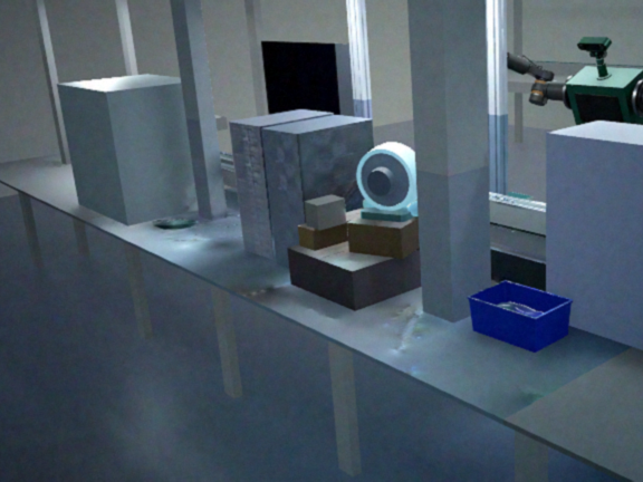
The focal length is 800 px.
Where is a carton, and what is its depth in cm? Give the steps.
Position in the image: (367, 235)
Edges: (383, 221), (383, 256)
Apparent span = 256 - 221 = 35 px
Real span ≈ 12.0 cm
Depth = focal length · real span / apparent span = 800 · 12.0 / 35 = 274.3 cm
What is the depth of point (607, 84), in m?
3.533
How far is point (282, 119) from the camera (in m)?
3.108
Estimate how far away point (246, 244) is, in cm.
325.9
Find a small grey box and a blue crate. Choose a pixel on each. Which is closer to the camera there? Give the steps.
Small grey box: at (326, 205), depth ≈ 276.7 cm
Blue crate: at (487, 324), depth ≈ 236.5 cm
Comparison: 236.5 < 276.7
Closer to the camera: blue crate
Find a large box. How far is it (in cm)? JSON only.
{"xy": [326, 273], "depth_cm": 268.2}
